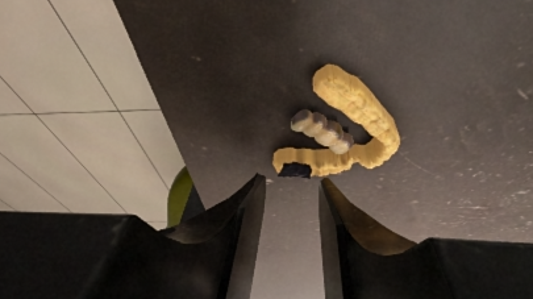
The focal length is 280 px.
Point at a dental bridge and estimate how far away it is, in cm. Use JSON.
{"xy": [325, 135], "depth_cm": 13.5}
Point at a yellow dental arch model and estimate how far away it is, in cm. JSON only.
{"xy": [337, 88], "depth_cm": 11.2}
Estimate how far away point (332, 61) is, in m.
0.116
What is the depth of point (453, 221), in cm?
20.7
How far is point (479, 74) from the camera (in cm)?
11.7
